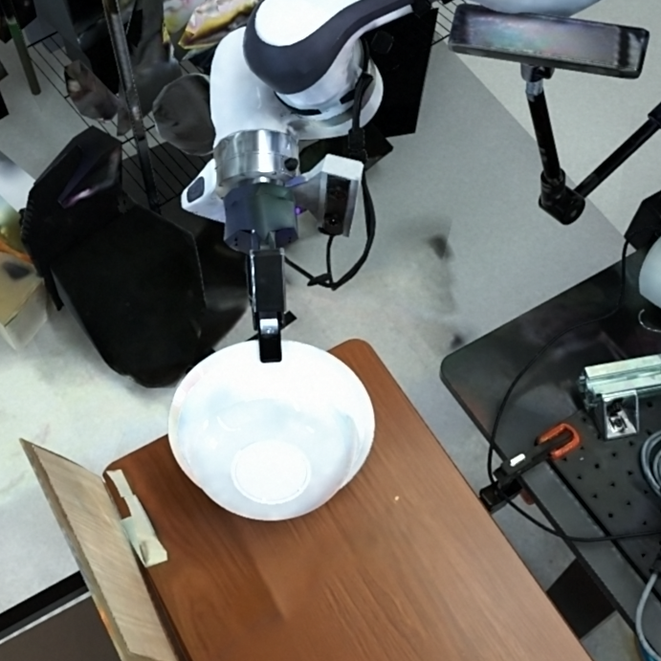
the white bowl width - 181 mm
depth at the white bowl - 859 mm
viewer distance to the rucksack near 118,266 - 1817 mm
